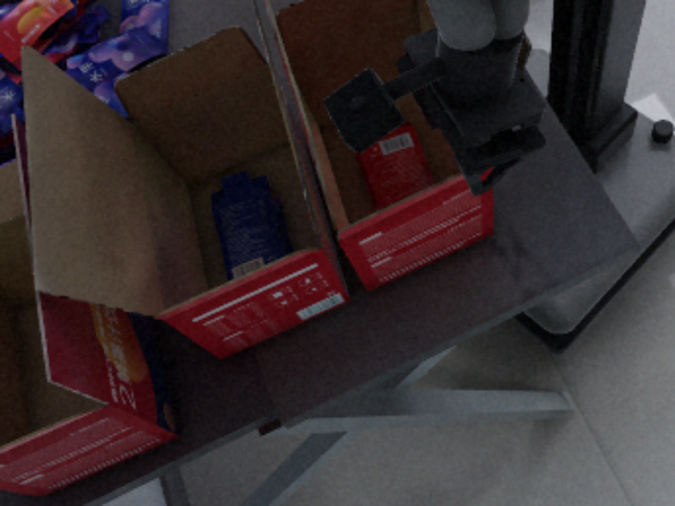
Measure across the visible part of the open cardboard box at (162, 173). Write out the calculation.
Physical size ≈ 20.9 cm
Opposite edges: (31, 217), (299, 129)
Size in the image = √((299 - 31)² + (217 - 129)²) = 282 px
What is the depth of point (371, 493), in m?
1.422
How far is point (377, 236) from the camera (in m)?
0.668
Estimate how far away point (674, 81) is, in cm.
170.6
